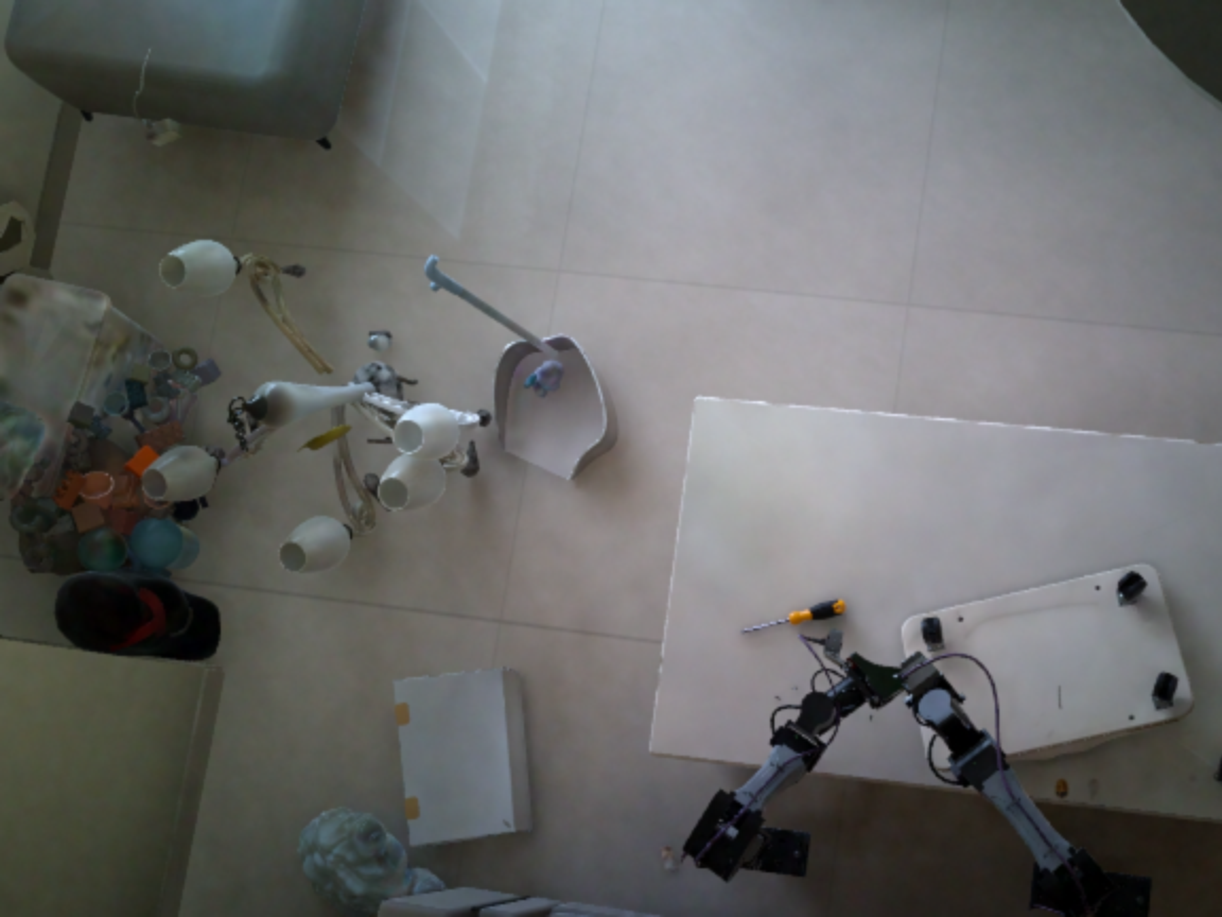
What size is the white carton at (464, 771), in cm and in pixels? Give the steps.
Physical span ~ 34.9 cm
Edges: (455, 673), (472, 840)
Span in pixels = sqrt((472 - 455)**2 + (840 - 673)**2) = 168 px
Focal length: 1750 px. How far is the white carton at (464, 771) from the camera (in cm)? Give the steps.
Depth = focal length * physical span / span in pixels = 1750 * 34.9 / 168 = 363.5 cm
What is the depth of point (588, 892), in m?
3.696
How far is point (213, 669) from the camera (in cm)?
384.0
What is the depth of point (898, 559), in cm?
330.3
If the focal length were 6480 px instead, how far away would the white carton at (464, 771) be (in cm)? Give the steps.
Depth = focal length * physical span / span in pixels = 6480 * 34.9 / 168 = 1346.1 cm
